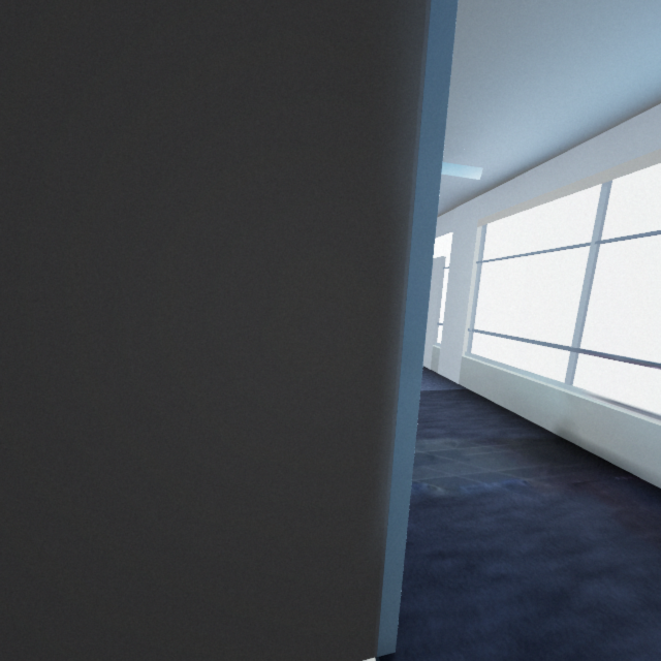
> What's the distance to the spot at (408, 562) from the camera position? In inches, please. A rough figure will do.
45
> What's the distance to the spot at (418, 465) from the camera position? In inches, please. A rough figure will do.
71
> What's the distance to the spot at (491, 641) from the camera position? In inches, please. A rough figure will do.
35
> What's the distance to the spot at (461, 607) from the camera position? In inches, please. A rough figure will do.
39
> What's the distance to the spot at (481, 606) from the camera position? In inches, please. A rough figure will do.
39
